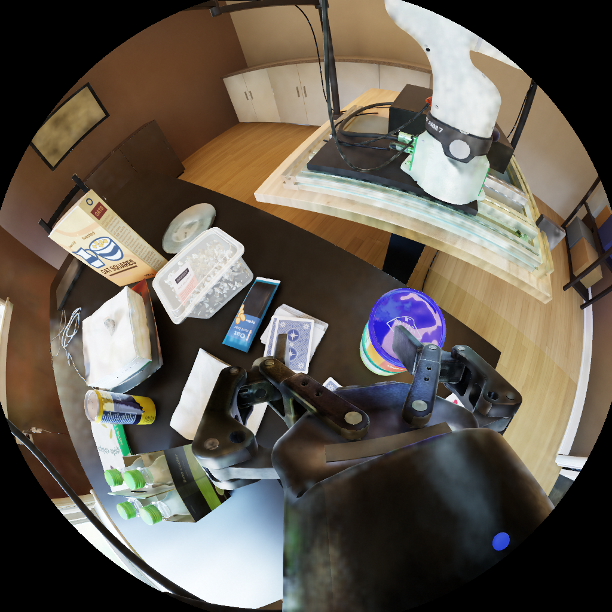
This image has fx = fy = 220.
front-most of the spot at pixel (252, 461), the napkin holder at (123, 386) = the spot at pixel (252, 461)
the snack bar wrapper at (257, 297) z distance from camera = 378 millimeters
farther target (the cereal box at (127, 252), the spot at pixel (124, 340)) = the cereal box at (127, 252)
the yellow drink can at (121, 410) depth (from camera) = 250 millimeters
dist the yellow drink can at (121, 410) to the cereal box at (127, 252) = 326 millimeters
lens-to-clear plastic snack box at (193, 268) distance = 355 millimeters
